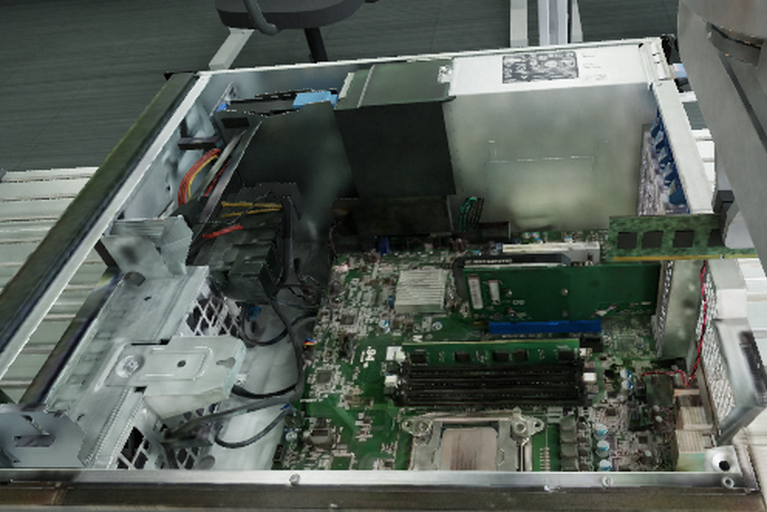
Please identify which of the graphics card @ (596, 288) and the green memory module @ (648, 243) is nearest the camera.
The green memory module is the nearer one.
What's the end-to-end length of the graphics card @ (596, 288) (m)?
Around 0.158 m long.
